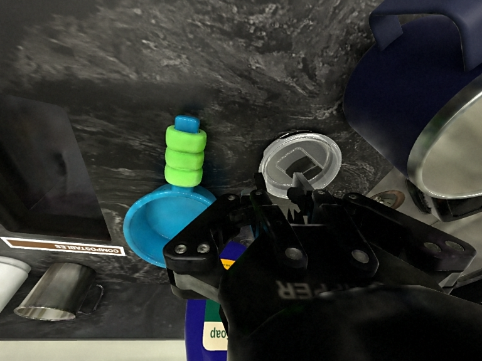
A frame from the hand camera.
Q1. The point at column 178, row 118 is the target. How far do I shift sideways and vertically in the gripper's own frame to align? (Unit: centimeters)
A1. Left 8.6 centimeters; up 5.6 centimeters

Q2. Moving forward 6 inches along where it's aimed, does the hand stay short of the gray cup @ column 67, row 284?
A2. Nope

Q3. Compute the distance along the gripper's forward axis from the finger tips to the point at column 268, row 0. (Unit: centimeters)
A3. 1.3 centimeters

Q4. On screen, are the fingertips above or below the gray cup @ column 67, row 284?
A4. Above

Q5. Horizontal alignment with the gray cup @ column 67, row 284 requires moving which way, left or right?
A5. Left

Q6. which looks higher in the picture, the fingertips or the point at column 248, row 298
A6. The fingertips

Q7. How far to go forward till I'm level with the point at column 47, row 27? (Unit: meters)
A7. 0.013 meters

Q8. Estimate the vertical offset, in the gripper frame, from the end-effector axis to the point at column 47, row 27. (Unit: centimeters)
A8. Up 11.7 centimeters

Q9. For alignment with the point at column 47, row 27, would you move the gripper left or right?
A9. Left

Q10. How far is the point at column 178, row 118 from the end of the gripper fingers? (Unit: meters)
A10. 0.103 meters

